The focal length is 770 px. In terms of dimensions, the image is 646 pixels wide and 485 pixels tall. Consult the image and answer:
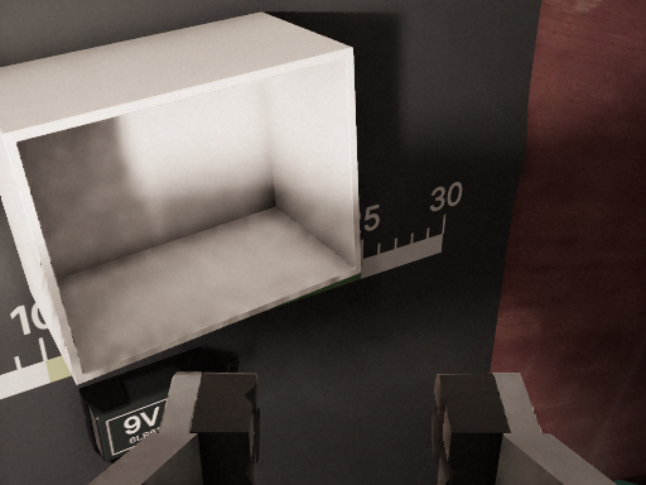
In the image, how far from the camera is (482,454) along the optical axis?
0.406 ft

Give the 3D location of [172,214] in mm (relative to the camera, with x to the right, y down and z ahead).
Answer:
(-59, -11, 302)

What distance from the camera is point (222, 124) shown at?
296mm

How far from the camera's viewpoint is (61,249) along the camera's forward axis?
0.931ft

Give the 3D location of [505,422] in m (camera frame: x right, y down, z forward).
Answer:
(0.029, 0.029, 0.123)

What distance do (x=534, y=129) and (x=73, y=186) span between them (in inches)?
9.35

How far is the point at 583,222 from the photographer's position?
1.501 ft

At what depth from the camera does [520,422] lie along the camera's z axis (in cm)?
12.3

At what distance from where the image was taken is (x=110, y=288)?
28.1 cm

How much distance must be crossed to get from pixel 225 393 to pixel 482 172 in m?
0.282

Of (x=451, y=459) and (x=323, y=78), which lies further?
(x=323, y=78)

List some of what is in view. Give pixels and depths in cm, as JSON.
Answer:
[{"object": "white box", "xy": [107, 174], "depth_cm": 28.1}]

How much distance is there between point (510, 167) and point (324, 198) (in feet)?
0.484

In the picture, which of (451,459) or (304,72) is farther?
(304,72)

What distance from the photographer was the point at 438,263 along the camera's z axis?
1.316ft

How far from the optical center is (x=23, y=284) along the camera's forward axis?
28.4cm

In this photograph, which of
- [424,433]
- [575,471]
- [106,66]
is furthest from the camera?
[424,433]

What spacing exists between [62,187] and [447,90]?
6.96 inches
